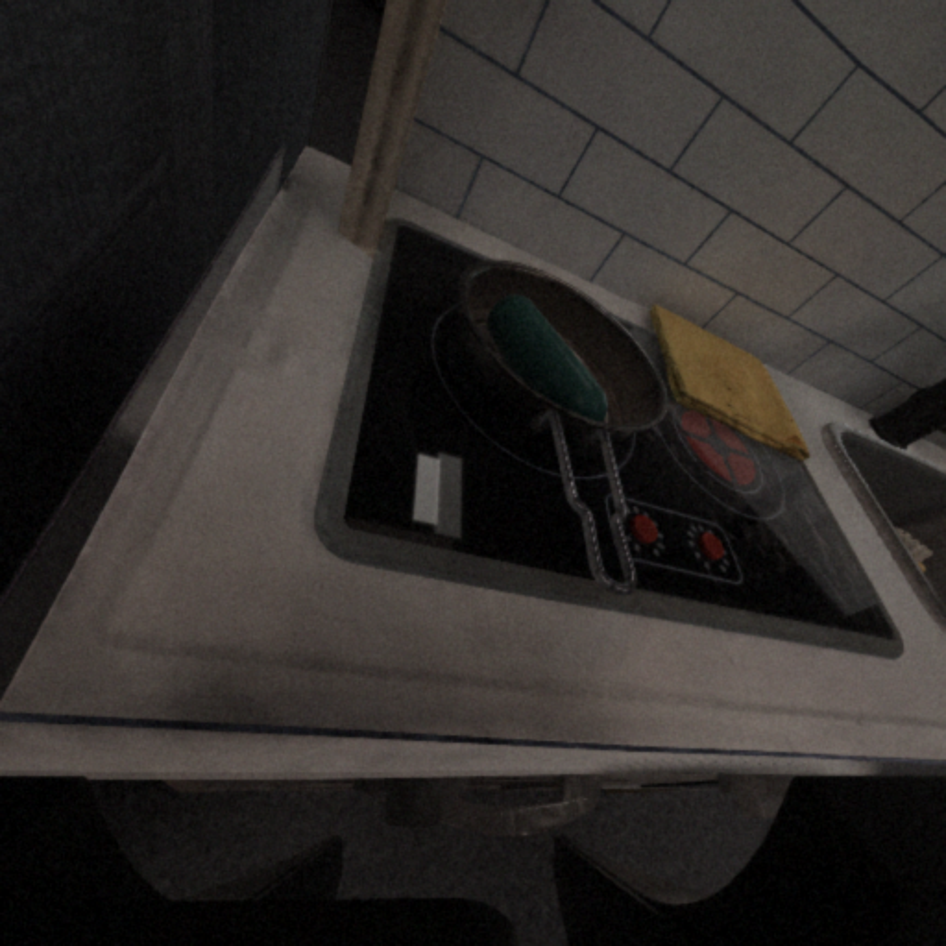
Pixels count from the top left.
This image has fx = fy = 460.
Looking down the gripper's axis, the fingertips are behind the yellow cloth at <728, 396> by 0.168 metres.
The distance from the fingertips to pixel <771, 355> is 0.393 metres.
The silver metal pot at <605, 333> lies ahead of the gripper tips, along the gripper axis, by 0.122 metres.
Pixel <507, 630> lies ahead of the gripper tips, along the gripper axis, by 0.020 metres.
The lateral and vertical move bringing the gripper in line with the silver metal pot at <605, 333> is 0.074 metres to the right and 0.153 metres up.
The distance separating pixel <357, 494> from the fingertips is 0.105 metres.
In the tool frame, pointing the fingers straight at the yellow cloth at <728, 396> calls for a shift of 0.166 metres to the right and 0.121 metres up.
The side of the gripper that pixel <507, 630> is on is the right.
